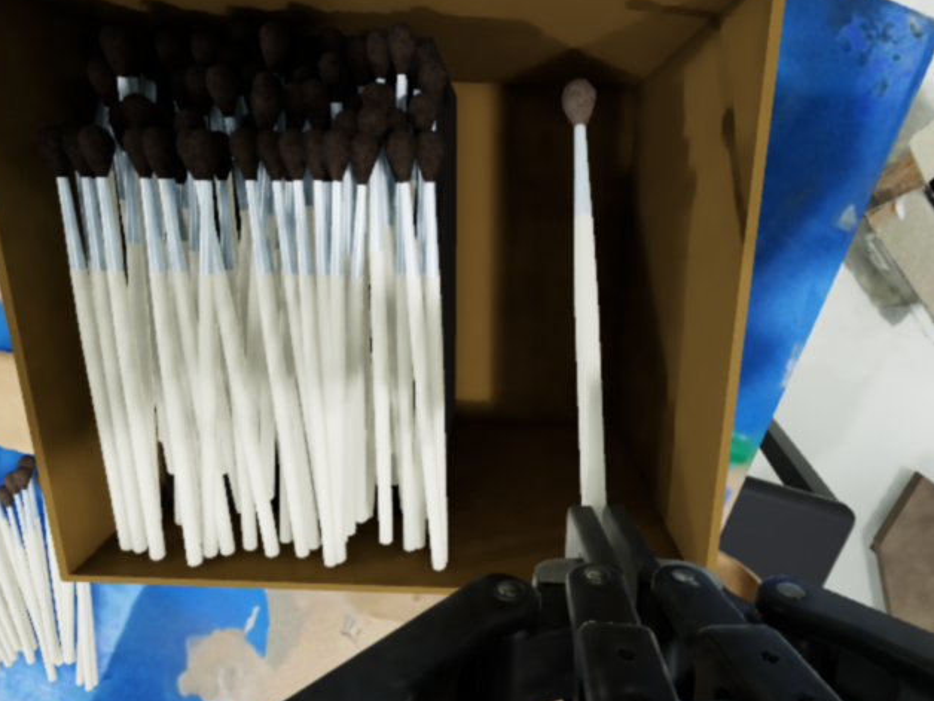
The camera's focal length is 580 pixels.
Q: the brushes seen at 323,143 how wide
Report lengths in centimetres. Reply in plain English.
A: About 19.0 centimetres, judging by the image.
